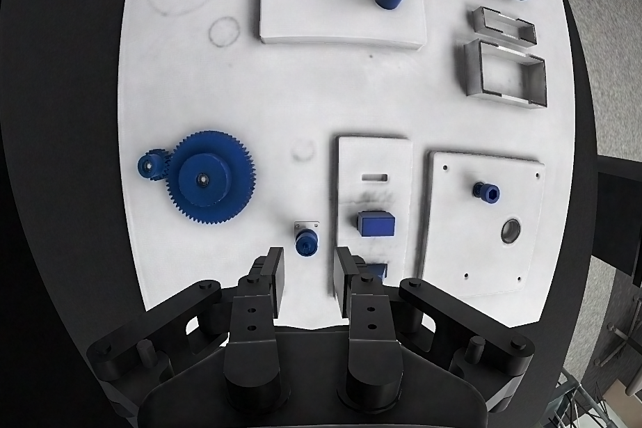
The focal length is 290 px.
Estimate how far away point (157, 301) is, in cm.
22.0
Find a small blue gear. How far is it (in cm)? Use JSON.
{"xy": [156, 159], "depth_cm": 17.1}
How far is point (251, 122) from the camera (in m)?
0.18
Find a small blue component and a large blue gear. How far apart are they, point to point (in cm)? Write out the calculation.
Small blue component: at (306, 236), depth ≈ 17.7 cm
Large blue gear: at (230, 181), depth ≈ 18.1 cm
Offset across the image ≈ 5.9 cm
Depth offset = 18.1 - 17.7 = 0.4 cm
Distance = √(offset across the image² + depth offset²) = √(5.9² + 0.4²) = 5.9 cm
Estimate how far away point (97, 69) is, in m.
0.17
